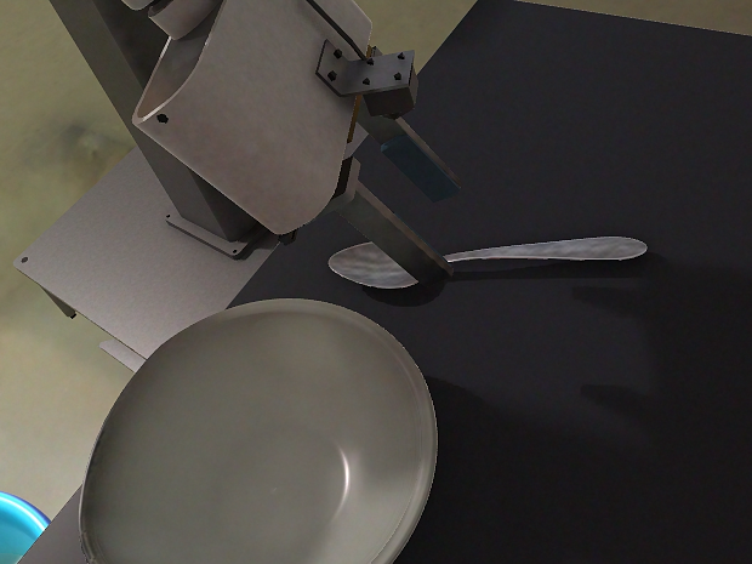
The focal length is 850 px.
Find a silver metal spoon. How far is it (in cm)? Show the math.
Position in the image: (624, 248)
Opposite edges: (475, 250), (646, 248)
Span in the image = √((646 - 475)² + (250 - 248)²) = 171 px
Actual span ≈ 10.6 cm
Depth = focal length · actual span / span in the image = 850 · 10.6 / 171 = 52.7 cm
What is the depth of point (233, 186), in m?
0.384
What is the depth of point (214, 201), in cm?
121.1
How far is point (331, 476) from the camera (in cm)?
50.4
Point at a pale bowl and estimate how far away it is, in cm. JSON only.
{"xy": [339, 442], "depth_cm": 51.4}
